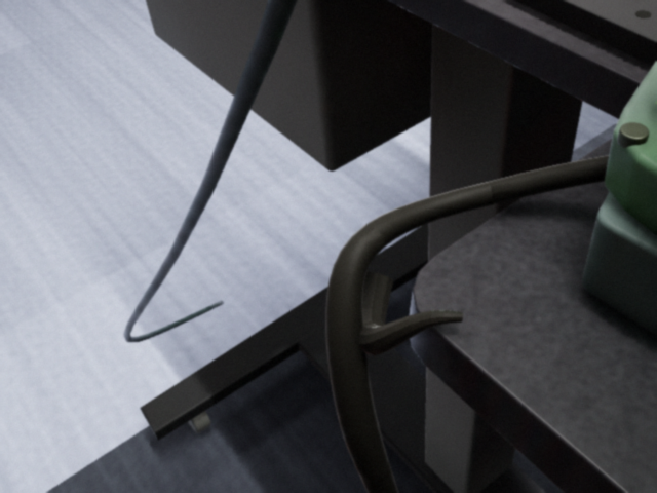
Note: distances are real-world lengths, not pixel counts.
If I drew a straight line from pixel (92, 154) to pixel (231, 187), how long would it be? About 0.37 metres apart.
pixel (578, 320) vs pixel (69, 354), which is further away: Pixel (69, 354) is further.
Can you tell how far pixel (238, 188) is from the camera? I'd say 1.57 metres.
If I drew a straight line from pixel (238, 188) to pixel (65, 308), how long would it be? My estimate is 0.43 metres.
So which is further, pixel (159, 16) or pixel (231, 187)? I'd go with pixel (231, 187).
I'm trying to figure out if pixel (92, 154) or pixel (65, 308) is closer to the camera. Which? The nearer one is pixel (65, 308).
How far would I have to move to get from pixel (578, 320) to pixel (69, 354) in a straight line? Around 1.22 metres, point to point.
